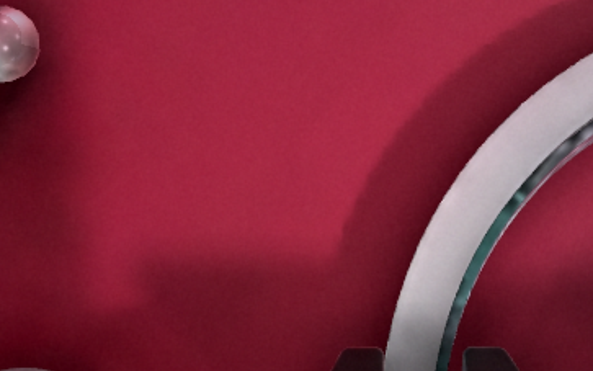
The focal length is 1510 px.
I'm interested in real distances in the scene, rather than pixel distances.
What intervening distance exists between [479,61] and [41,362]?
0.059 metres

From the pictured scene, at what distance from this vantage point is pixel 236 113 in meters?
0.168

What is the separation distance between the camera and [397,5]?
0.167 meters

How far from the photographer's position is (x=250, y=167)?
0.167 meters

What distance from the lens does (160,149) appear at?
168mm

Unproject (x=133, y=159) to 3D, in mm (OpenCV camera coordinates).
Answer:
(-18, -3, 168)

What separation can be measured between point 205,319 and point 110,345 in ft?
0.036

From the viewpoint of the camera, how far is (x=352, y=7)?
0.167 m

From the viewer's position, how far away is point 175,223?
16.8 centimetres

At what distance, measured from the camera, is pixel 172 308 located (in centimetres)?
16.7

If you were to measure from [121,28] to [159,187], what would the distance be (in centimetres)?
1.8

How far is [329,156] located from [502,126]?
0.073 feet

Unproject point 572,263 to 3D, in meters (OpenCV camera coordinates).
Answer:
(0.030, 0.009, 0.165)

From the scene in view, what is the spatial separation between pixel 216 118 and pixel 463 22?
2.9cm

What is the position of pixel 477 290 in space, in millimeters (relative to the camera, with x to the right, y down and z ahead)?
(20, 12, 166)

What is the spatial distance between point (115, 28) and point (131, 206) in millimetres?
20

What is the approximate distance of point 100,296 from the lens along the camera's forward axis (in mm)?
168

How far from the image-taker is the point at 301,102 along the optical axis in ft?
0.549
